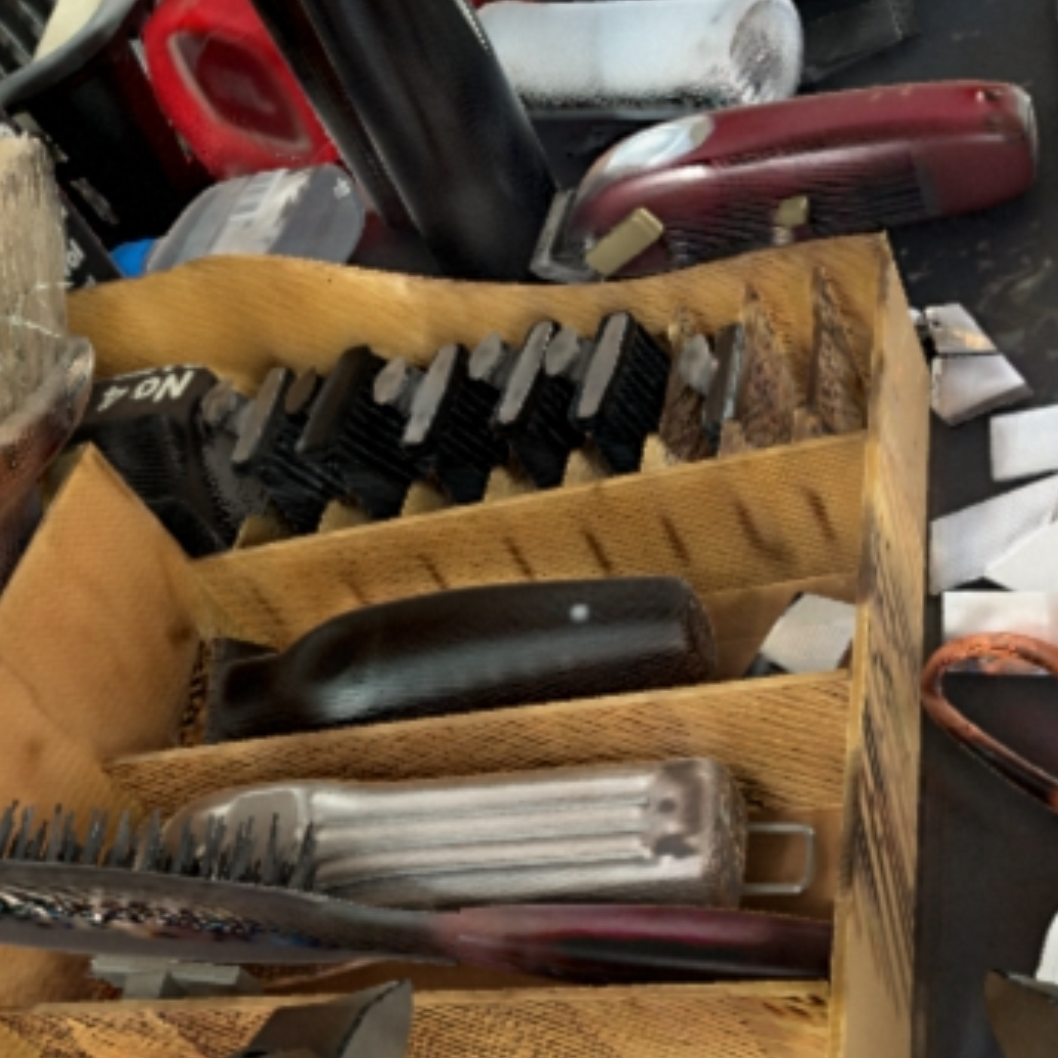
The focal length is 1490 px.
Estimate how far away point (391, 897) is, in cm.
37.2
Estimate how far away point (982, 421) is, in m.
0.450
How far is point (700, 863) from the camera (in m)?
0.348
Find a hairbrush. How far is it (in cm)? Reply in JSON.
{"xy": [617, 946], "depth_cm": 33.5}
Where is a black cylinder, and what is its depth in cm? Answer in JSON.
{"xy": [446, 176], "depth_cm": 56.4}
